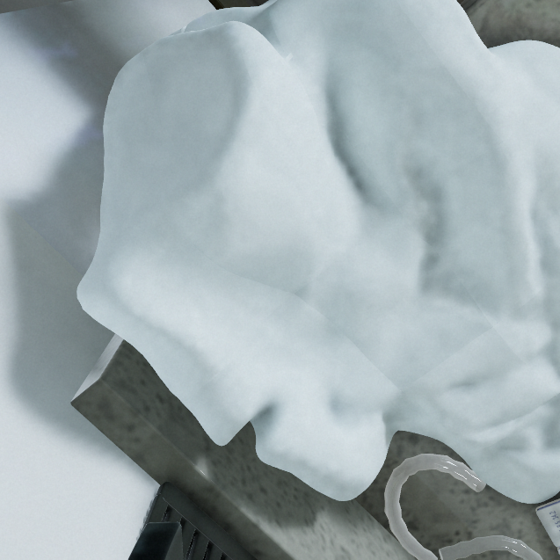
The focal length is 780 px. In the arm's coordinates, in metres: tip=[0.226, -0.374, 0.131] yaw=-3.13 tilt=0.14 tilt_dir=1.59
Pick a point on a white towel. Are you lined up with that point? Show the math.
White towel: at (317, 194)
Spot straight below the gripper: (376, 261)
Offset right in the image ≈ -0.023 m
Offset up in the image ≈ 0.036 m
Image right, in the arm's axes = (cos(yaw), sin(yaw)) = (cos(-3.13), sin(-3.13)) = (-1.000, -0.012)
Image up, in the arm's axes = (-sin(yaw), cos(yaw)) = (0.012, -1.000)
Move = offset right · image right + offset up · image up = -0.023 · (-1.000, -0.012) + 0.036 · (0.012, -1.000) = (0.023, -0.036) m
Target = tip + move = (0.226, -0.374) + (0.023, -0.036) = (0.249, -0.410) m
Distance to move = √(0.023² + (-0.036)²) = 0.043 m
Lined up (within 0.02 m)? 0.043 ≥ 0.02, so no
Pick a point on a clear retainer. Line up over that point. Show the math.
Clear retainer: at (459, 549)
Spot straight below the gripper: (376, 261)
Offset right in the image ≈ 0.047 m
Offset up in the image ≈ -0.195 m
Image right, in the arm's axes = (cos(yaw), sin(yaw)) = (cos(-3.13), sin(-3.13)) = (-1.000, -0.012)
Image up, in the arm's axes = (-sin(yaw), cos(yaw)) = (0.012, -1.000)
Move = offset right · image right + offset up · image up = 0.047 · (-1.000, -0.012) + (-0.195) · (0.012, -1.000) = (-0.049, 0.194) m
Target = tip + move = (0.226, -0.374) + (-0.049, 0.194) = (0.177, -0.180) m
Distance to move = √((-0.049)² + 0.194²) = 0.200 m
Lined up before moving (within 0.02 m)? 0.200 ≥ 0.02, so no
